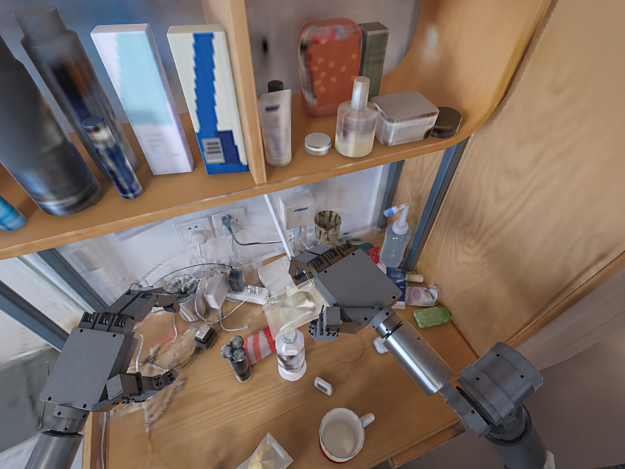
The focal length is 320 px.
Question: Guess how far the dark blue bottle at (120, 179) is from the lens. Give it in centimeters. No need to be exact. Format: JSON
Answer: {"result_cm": 42}

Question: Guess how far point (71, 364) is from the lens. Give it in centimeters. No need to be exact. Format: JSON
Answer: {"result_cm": 47}

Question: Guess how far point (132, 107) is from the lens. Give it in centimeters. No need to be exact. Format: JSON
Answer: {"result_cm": 40}

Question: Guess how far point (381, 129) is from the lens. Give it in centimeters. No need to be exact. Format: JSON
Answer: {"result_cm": 53}

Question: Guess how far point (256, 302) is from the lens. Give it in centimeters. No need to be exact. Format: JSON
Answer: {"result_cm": 91}

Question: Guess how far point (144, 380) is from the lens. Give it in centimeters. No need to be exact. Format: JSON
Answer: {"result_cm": 48}

